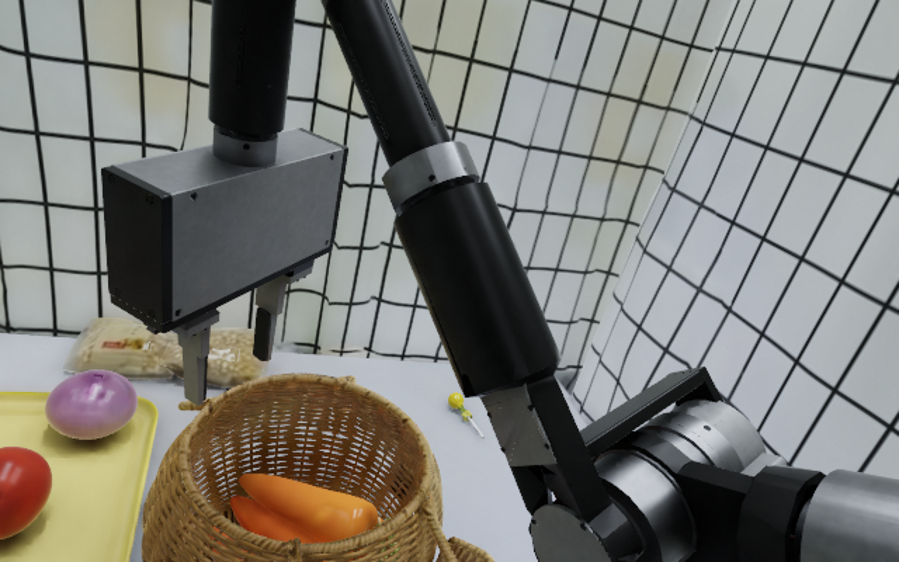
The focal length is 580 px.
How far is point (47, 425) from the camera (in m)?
0.611
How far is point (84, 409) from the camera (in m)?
0.573
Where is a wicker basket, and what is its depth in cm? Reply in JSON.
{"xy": [423, 531], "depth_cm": 45.0}
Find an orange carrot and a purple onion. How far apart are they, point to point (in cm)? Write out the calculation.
Orange carrot: at (278, 493), depth ≈ 52.9 cm
Purple onion: at (84, 405), depth ≈ 57.4 cm
Difference across the image ≈ 21.6 cm
Depth difference = 57.4 - 52.9 = 4.5 cm
Distance = √(difference across the image² + depth difference²) = √(21.6² + 4.5²) = 22.1 cm
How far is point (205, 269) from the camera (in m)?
0.330
